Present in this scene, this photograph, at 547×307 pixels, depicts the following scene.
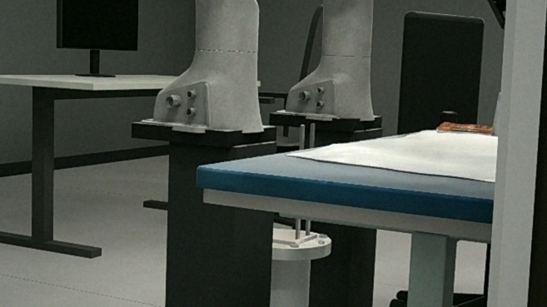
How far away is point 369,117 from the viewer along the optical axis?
2.068m

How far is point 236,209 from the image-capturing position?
5.257 feet

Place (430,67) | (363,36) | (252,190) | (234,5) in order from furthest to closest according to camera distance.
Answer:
(430,67), (363,36), (234,5), (252,190)

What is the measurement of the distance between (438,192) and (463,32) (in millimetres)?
2096

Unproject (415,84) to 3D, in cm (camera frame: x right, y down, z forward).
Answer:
(45.2, -22.1, 298.5)

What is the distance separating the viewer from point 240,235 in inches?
63.78

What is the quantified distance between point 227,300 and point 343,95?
617 millimetres

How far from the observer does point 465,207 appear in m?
1.097

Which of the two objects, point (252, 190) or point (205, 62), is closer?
point (252, 190)

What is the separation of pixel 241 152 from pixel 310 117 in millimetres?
482

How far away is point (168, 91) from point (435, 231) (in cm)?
68.9

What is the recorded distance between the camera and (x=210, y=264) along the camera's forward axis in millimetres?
1629

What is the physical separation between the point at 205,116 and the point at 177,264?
0.275 metres

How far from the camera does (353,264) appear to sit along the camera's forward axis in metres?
2.064

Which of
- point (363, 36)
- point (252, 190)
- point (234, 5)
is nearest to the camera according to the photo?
point (252, 190)

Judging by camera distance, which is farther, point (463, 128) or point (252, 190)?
point (463, 128)

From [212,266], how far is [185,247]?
0.065 meters

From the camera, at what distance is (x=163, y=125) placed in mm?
1643

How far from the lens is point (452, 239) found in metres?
1.240

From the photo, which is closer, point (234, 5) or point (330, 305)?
point (234, 5)

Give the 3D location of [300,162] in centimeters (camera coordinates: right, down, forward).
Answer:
(4.1, 1.4, 137.8)

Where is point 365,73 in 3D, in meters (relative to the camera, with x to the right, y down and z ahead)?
(0.204, -0.176, 2.065)

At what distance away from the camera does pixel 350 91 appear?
6.711 feet
